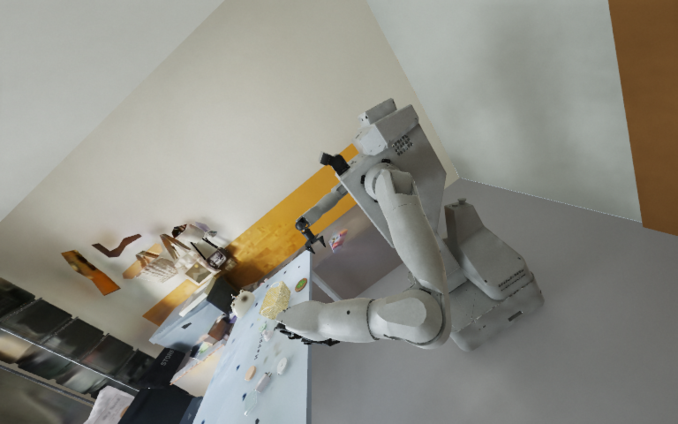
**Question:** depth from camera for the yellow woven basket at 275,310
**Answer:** I'd estimate 1.134 metres.

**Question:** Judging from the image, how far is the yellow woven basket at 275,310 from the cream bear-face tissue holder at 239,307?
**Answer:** Looks like 0.484 metres.

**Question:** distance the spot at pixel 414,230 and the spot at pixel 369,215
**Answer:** Roughly 0.365 metres.

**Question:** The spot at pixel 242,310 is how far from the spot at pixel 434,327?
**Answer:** I get 1.433 metres.

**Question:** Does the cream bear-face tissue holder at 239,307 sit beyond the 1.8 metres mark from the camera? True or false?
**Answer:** false

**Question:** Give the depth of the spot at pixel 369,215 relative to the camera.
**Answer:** Its depth is about 0.900 metres.

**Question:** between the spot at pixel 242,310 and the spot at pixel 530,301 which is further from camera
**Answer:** Looks like the spot at pixel 242,310.

